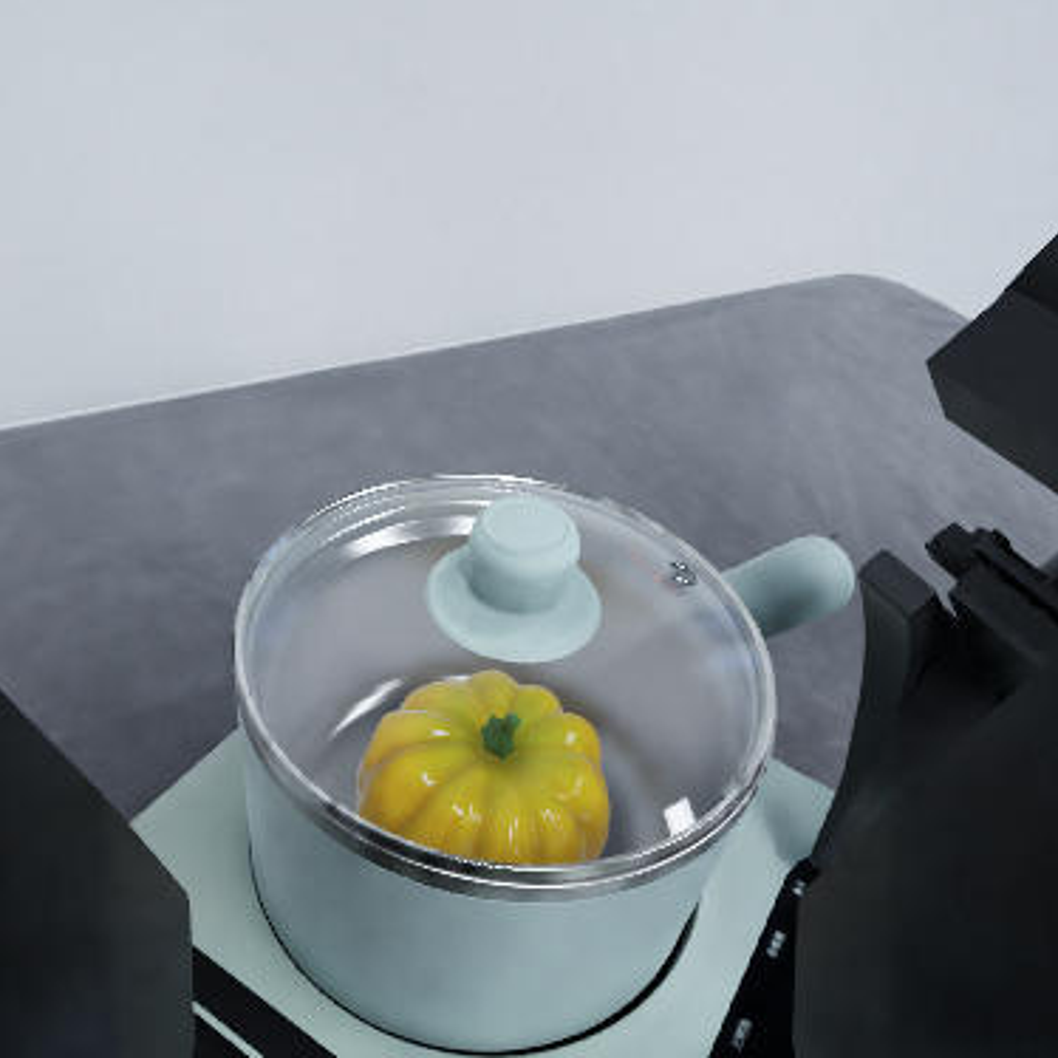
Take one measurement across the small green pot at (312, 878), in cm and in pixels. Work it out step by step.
Actual size: about 12.8 cm
Opposite edges: (254, 868), (701, 892)
Size in pixels = sqrt((701 - 254)^2 + (892 - 868)^2) = 448 px
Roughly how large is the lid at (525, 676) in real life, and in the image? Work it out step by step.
Actual size: about 15.2 cm
Opposite edges: (234, 676), (771, 676)
Size in pixels = 771 - 234 = 537 px
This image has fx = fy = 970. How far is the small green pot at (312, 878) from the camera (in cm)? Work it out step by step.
Depth = focal length * actual size / size in pixels = 970 * 12.8 / 448 = 27.7 cm
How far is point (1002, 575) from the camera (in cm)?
25.0
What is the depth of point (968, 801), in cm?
4.4
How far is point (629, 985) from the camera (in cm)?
28.5
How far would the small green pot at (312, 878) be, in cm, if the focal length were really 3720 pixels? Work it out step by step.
Depth = focal length * actual size / size in pixels = 3720 * 12.8 / 448 = 106.3 cm
